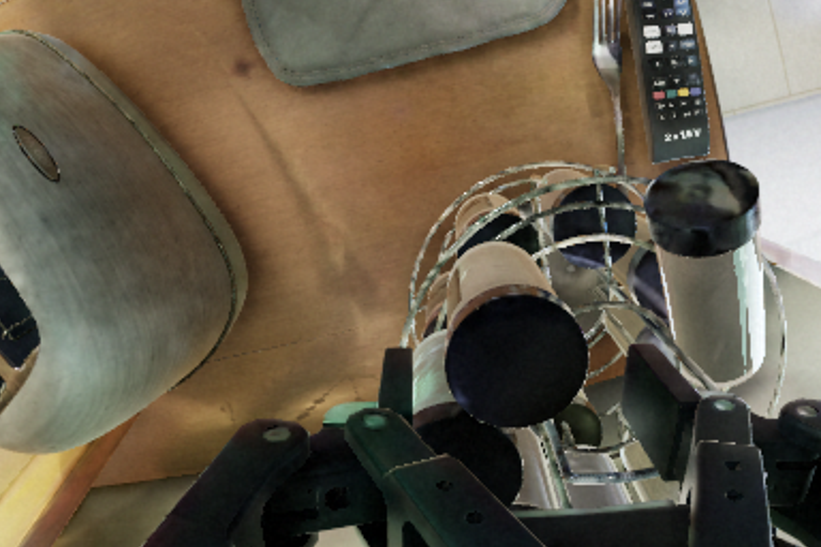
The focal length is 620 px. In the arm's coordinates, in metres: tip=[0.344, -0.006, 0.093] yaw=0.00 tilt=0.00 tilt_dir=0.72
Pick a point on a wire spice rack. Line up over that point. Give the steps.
Wire spice rack: pixel (569, 289)
Where the gripper would land: (511, 352)
Offset right in the picture ≈ 0.077 m
Offset up in the picture ≈ -0.053 m (measured in the arm's xy plane; from this camera angle, the point appears above the landing spot)
Picture right, in the arm's axes = (cos(yaw), sin(yaw)) = (cos(0.00), sin(0.00)) = (1.000, 0.000)
Picture up, in the arm's axes = (-sin(yaw), cos(yaw)) = (0.000, 1.000)
Move = offset right × picture right + offset up × picture up = 0.077 × (1.000, 0.000) + (-0.053) × (0.000, 1.000) = (0.077, -0.053) m
Target = tip + move = (0.344, -0.006) + (0.077, -0.053) = (0.421, -0.059) m
Distance to move = √(0.077² + (-0.053)²) = 0.093 m
Lined up before moving (within 0.02 m)? 0.093 ≥ 0.02, so no
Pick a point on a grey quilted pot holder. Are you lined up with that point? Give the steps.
Grey quilted pot holder: pixel (315, 18)
Where the gripper would land: (511, 352)
Offset right in the picture ≈ -0.097 m
Offset up in the picture ≈ 0.125 m
Picture right, in the arm's axes = (cos(yaw), sin(yaw)) = (cos(0.00), sin(0.00)) = (1.000, 0.000)
Picture up, in the arm's axes = (-sin(yaw), cos(yaw)) = (0.000, 1.000)
Move = offset right × picture right + offset up × picture up = -0.097 × (1.000, 0.000) + 0.125 × (0.000, 1.000) = (-0.097, 0.125) m
Target = tip + move = (0.344, -0.006) + (-0.097, 0.125) = (0.247, 0.119) m
Distance to move = √((-0.097)² + 0.125²) = 0.158 m
Lined up (within 0.02 m)? 0.158 ≥ 0.02, so no
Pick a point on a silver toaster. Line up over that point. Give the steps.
Silver toaster: pixel (95, 298)
Where the gripper would land: (511, 352)
Offset right in the picture ≈ -0.178 m
Offset up in the picture ≈ -0.016 m (measured in the arm's xy plane; from this camera angle, the point appears above the landing spot)
Picture right, in the arm's axes = (cos(yaw), sin(yaw)) = (cos(0.00), sin(0.00)) = (1.000, 0.000)
Picture up, in the arm's axes = (-sin(yaw), cos(yaw)) = (0.000, 1.000)
Move = offset right × picture right + offset up × picture up = -0.178 × (1.000, 0.000) + (-0.016) × (0.000, 1.000) = (-0.178, -0.016) m
Target = tip + move = (0.344, -0.006) + (-0.178, -0.016) = (0.166, -0.022) m
Distance to move = √((-0.178)² + (-0.016)²) = 0.179 m
Lined up before moving (within 0.02 m)? 0.179 ≥ 0.02, so no
